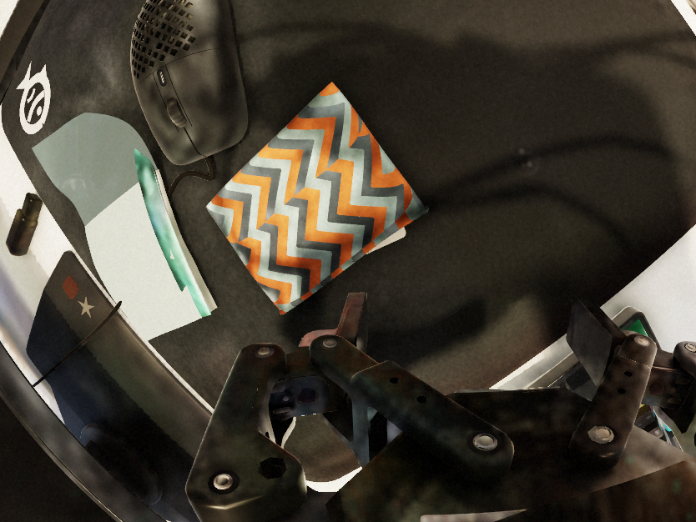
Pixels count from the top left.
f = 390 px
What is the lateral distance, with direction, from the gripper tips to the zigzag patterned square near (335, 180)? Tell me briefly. 0.062m to the left.
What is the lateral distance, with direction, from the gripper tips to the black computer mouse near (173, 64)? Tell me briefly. 0.143m to the left.
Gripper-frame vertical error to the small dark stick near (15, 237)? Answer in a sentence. Move 0.028m up.
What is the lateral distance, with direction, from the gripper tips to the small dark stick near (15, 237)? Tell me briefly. 0.354m to the left.
